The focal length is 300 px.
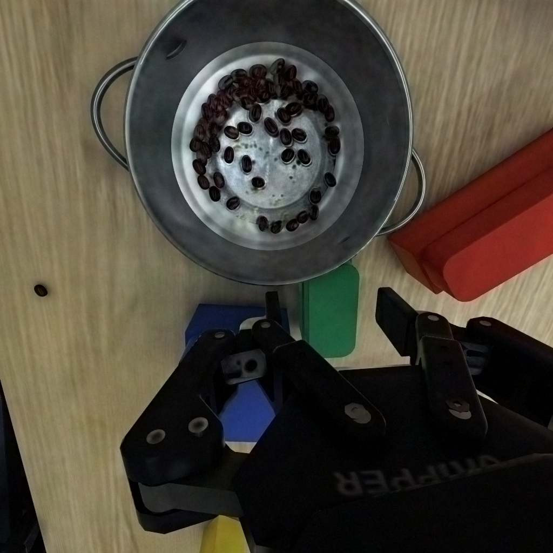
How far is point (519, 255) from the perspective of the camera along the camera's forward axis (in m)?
0.141

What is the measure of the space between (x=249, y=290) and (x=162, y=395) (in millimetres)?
125

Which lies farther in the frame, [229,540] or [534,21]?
[229,540]

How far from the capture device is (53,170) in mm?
176

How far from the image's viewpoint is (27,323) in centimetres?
21.0

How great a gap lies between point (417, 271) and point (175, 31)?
16.4 centimetres

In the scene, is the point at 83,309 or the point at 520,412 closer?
the point at 520,412

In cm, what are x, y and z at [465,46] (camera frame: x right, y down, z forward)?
(10.3, -12.5, 16.1)

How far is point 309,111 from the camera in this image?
0.552ft

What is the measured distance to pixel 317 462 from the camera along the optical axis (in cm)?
6.7

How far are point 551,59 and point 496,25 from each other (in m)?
0.038

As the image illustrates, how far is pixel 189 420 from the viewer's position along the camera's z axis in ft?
0.252

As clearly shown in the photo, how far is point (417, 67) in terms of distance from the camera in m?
0.164

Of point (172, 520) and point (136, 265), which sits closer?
point (172, 520)

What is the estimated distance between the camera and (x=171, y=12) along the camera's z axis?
0.107m

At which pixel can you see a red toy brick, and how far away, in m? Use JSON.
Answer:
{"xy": [520, 224], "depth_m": 0.136}

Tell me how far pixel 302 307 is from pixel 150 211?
0.347ft

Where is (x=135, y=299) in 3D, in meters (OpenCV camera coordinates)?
(-0.098, 0.016, 0.206)
